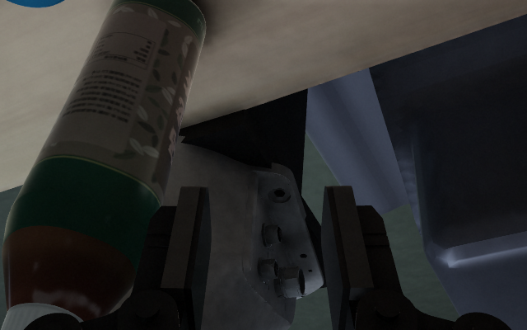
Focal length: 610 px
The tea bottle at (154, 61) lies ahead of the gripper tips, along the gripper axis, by 6.0 in.
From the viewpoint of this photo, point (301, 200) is 18.7 in away.
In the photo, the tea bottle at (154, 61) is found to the left of the gripper.
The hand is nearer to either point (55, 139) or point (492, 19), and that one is point (55, 139).
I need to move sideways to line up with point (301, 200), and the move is 1.1 in right.
